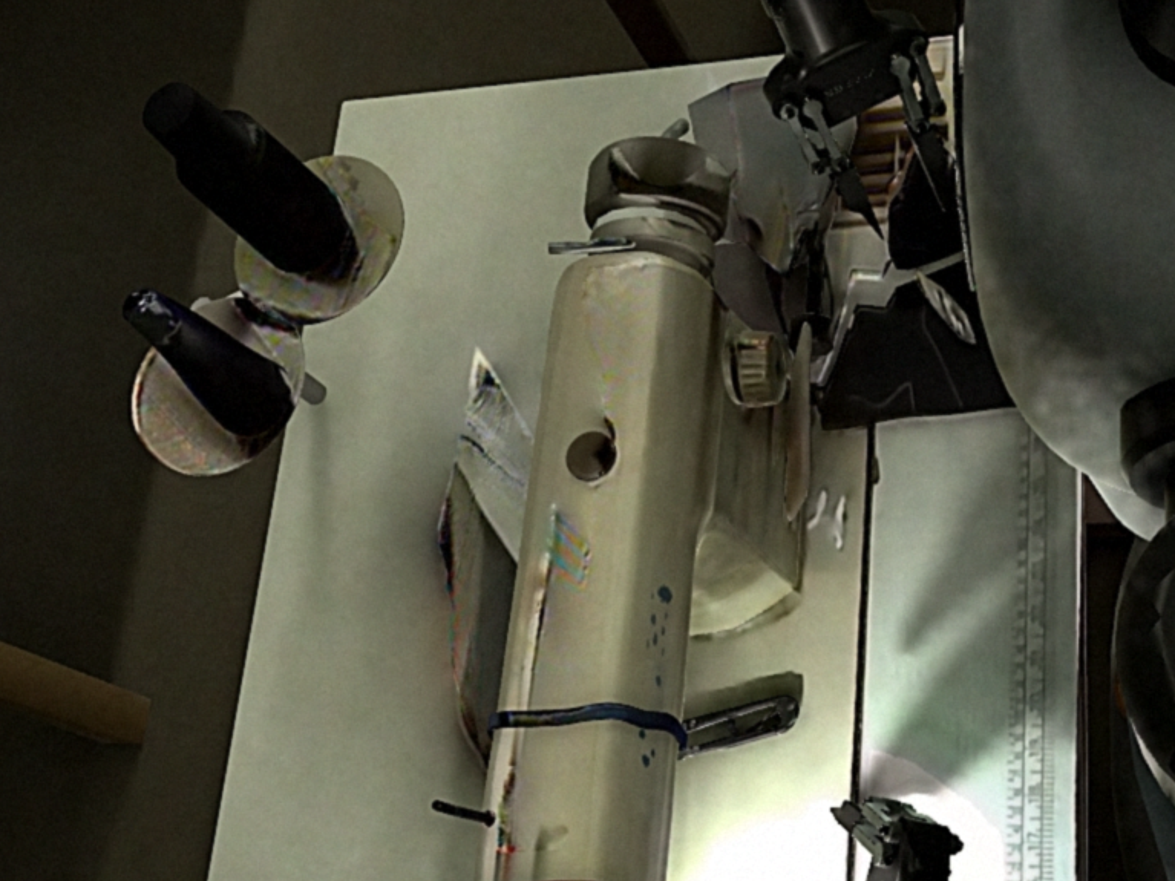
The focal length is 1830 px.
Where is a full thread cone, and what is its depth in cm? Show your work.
Pixel: (242, 158)
Opposite edges: (211, 210), (275, 138)
Size in pixels = sqrt((275 - 211)^2 + (210 - 138)^2) = 96 px
True size ≈ 5.3 cm
Distance from the camera = focal length * true size / size in pixels = 1830 * 5.3 / 96 = 101.0 cm
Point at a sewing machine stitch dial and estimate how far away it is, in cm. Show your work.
Pixel: (754, 382)
Opposite edges: (754, 331), (754, 407)
Size in pixels = 407 - 331 = 76 px
True size ≈ 4.1 cm
Distance from the camera = focal length * true size / size in pixels = 1830 * 4.1 / 76 = 98.7 cm
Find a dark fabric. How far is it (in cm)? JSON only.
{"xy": [909, 377], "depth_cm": 110.1}
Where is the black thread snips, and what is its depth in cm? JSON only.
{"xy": [791, 713], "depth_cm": 104.5}
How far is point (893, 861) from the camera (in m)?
0.865
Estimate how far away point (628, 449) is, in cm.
91.2
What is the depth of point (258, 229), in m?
1.033
